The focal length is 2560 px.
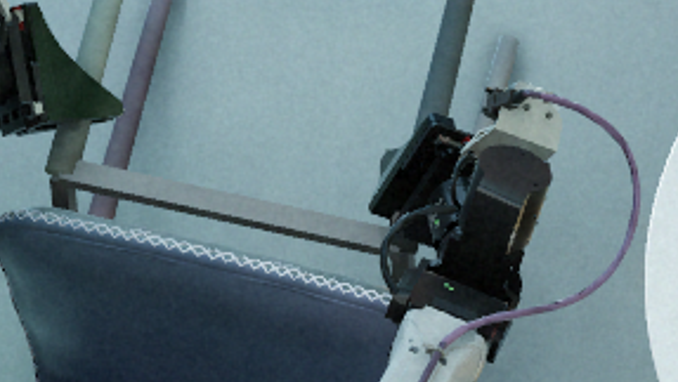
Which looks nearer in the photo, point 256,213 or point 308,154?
point 256,213

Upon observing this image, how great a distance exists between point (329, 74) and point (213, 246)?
48.8 centimetres

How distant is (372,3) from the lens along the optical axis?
2.545 meters

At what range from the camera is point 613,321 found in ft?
8.072

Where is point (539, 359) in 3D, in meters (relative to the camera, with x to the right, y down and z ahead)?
(0.193, 0.162, 2.455)

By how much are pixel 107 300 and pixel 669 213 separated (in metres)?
0.560

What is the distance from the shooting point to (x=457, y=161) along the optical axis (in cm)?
197.7

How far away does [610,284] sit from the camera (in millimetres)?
2469

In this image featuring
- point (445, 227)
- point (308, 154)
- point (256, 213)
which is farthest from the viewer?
point (308, 154)

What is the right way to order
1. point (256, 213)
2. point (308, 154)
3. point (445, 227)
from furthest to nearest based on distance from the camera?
point (308, 154) → point (256, 213) → point (445, 227)

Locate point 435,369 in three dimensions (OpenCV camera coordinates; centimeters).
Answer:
(6.7, 12.4, 177.4)

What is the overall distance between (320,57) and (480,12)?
6.51 inches

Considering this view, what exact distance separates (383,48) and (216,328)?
1.618 ft

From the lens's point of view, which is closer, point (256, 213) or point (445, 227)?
point (445, 227)

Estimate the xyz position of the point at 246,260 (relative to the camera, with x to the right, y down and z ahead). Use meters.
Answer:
(-0.074, 0.056, 2.060)

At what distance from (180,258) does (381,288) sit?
0.539 feet

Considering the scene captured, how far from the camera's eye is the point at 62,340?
2291 mm

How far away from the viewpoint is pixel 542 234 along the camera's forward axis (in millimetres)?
2483

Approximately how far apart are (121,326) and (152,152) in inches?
14.22

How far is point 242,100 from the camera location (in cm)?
252.9

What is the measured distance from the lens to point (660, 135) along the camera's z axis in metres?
2.500

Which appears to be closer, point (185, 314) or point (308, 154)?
point (185, 314)

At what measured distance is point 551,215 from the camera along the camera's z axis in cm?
248.7
